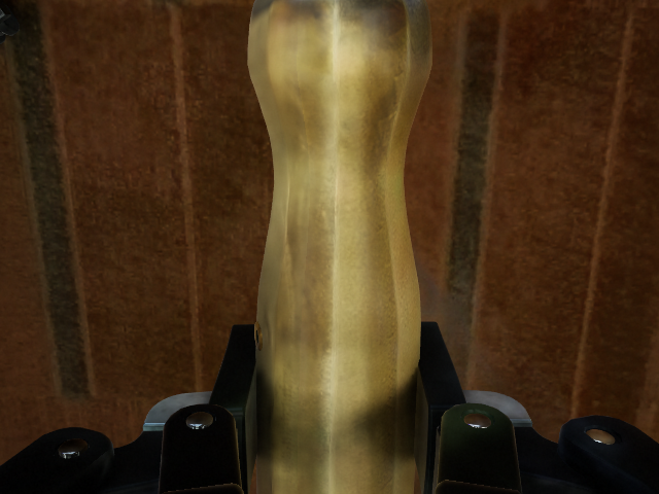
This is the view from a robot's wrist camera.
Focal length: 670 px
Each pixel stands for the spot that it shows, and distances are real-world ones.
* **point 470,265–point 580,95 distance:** 11.2 in
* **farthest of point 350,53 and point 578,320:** Point 578,320
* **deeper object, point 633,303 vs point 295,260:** Point 633,303
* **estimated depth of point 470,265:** 39.6 in
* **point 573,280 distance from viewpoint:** 40.0 in
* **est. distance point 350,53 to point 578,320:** 40.1 in
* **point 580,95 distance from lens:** 36.5 in
